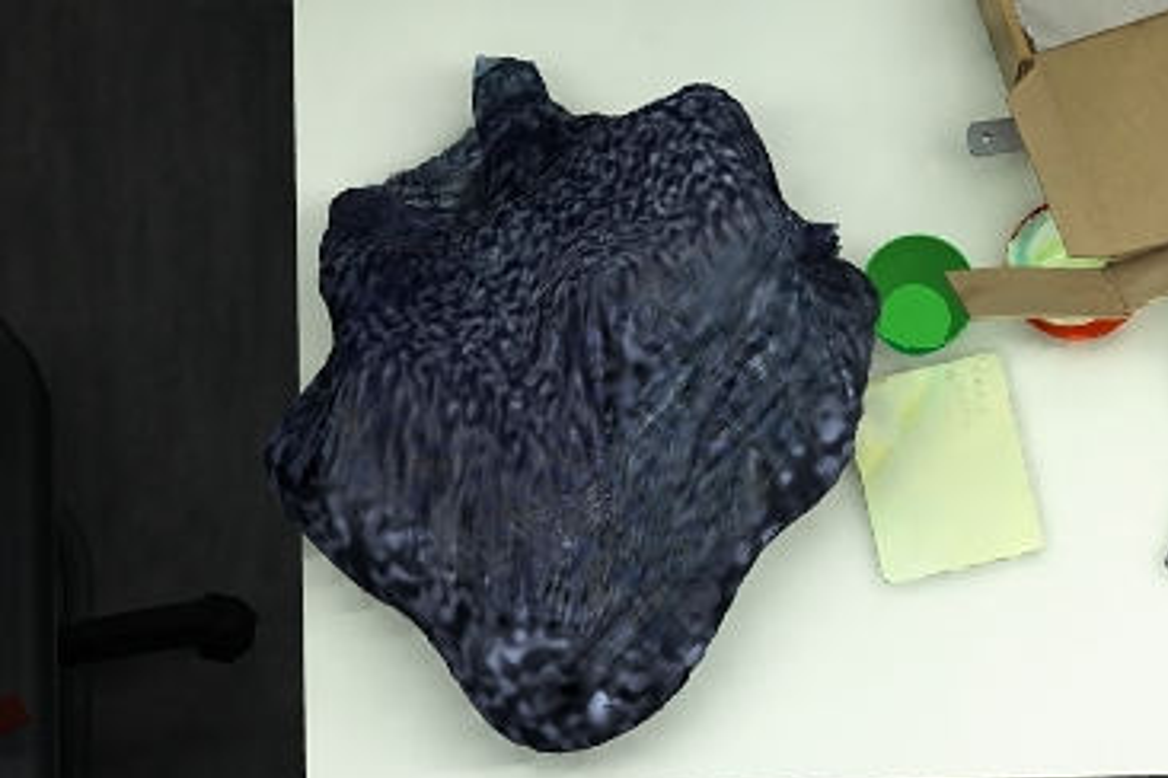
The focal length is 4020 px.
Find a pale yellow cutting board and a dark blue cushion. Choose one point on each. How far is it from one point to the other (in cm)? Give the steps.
Pale yellow cutting board: pixel (923, 505), depth ≈ 271.2 cm
Dark blue cushion: pixel (588, 400), depth ≈ 254.6 cm
Gap across the image ≈ 21.5 cm
Depth gap = 271.2 − 254.6 = 16.6 cm
Distance = √(gap across the image² + depth gap²) = √(21.5² + 16.6²) = 27.2 cm
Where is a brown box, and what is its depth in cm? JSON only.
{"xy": [1112, 119], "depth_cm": 263.1}
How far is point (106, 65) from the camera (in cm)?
351.2
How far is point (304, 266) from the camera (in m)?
2.718
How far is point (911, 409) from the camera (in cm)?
271.9
